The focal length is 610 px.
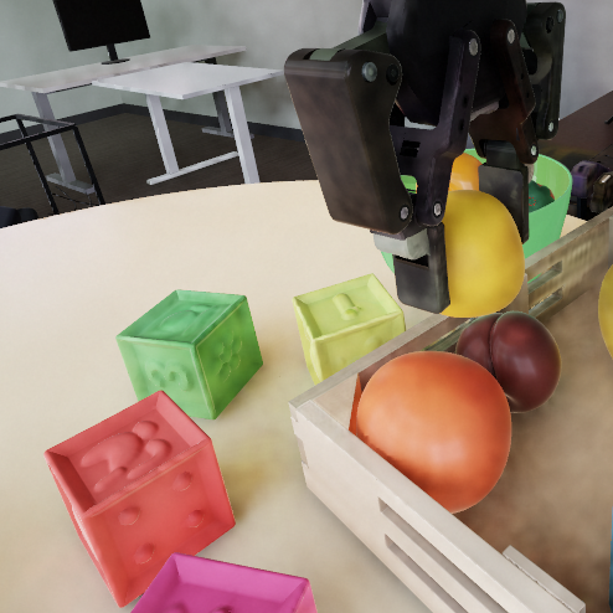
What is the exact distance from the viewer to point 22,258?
0.67 meters

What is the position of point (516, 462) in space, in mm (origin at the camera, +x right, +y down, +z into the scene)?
(105, 76, 300)

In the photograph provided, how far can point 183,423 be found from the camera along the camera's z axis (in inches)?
12.15

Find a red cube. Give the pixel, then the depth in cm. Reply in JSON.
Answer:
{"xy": [135, 482], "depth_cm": 28.1}

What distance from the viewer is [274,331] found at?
0.46m

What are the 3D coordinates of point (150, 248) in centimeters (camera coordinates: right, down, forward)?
(-14.4, -6.1, 63.1)

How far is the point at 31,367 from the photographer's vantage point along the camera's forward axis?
19.02 inches

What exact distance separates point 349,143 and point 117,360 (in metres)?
0.33

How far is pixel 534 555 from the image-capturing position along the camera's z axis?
259 millimetres

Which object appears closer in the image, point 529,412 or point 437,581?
point 437,581

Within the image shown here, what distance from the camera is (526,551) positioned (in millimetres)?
261

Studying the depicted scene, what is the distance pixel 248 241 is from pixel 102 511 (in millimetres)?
358

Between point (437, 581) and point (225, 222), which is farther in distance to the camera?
point (225, 222)

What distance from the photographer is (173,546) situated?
307 millimetres

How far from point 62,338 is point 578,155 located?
627 mm

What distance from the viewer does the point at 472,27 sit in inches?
7.64

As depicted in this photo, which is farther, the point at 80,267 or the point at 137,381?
the point at 80,267

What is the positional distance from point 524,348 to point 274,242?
1.097ft
